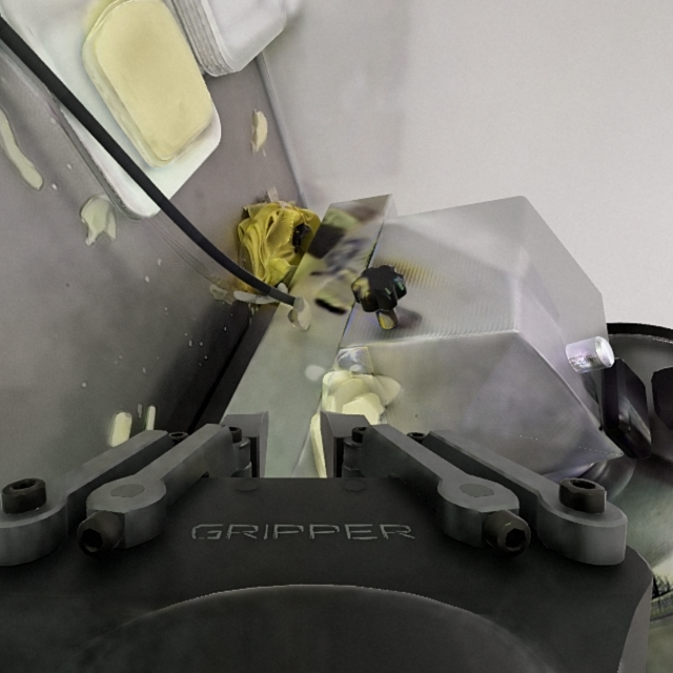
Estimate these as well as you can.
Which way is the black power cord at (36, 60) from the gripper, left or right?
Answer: Left
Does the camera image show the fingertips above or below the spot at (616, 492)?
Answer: Above
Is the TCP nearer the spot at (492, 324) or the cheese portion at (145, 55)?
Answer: The spot at (492, 324)
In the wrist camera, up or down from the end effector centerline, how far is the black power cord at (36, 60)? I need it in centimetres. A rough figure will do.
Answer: Up by 17 centimetres
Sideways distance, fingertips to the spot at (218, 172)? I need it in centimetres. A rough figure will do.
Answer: Left by 7 centimetres
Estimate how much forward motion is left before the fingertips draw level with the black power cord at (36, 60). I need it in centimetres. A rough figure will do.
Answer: Roughly 6 centimetres
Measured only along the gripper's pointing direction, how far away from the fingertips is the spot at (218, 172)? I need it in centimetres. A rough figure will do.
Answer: Roughly 25 centimetres
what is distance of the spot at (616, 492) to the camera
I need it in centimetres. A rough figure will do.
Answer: Roughly 34 centimetres
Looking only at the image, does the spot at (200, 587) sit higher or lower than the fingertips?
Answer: Lower
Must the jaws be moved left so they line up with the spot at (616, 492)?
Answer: Nope
